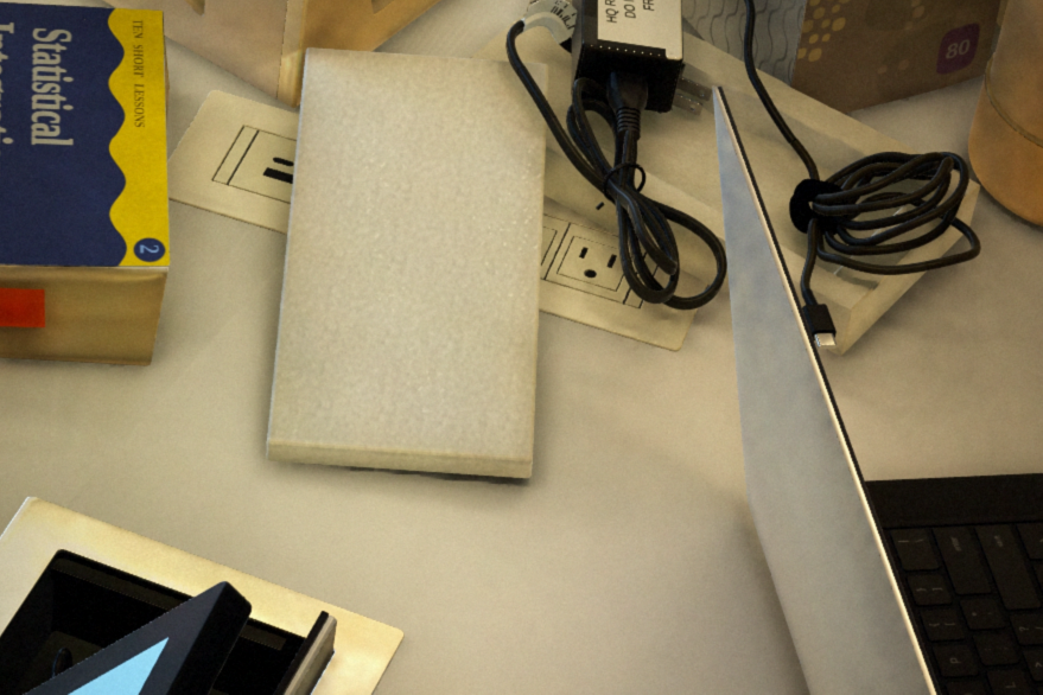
What's the camera's distance to the white foam block @ (445, 209)?
1.68 metres

What's the camera's distance to the black power adapter @ (648, 26)?
1.74 metres

Planning a pinch grasp: is the white foam block @ (445, 209) narrower than the 0.06 metres finger gap? (Y/N)
N

